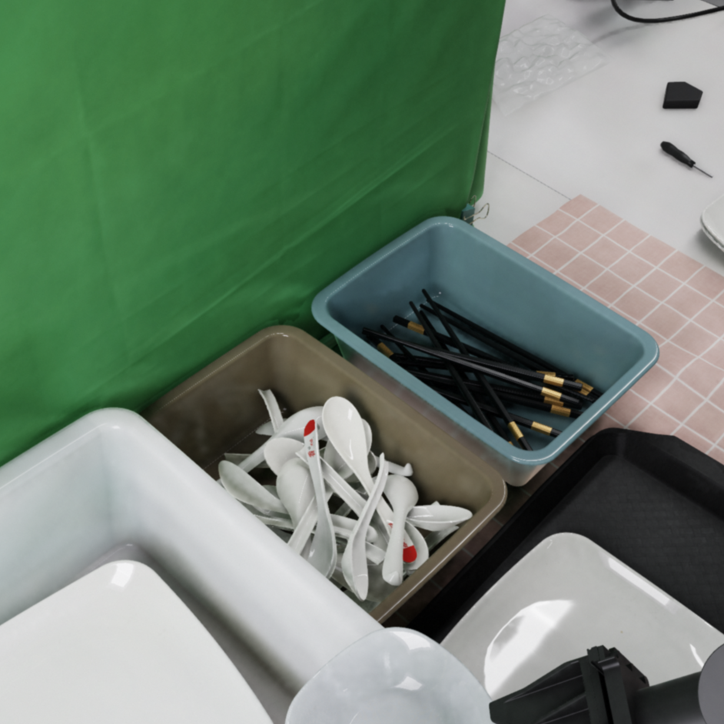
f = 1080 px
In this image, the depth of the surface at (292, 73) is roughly 0.893 meters.
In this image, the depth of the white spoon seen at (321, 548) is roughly 0.953 meters.
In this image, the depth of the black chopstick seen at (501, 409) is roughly 1.120 meters.
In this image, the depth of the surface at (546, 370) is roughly 1.171 meters.
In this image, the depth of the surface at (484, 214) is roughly 1.376 meters.
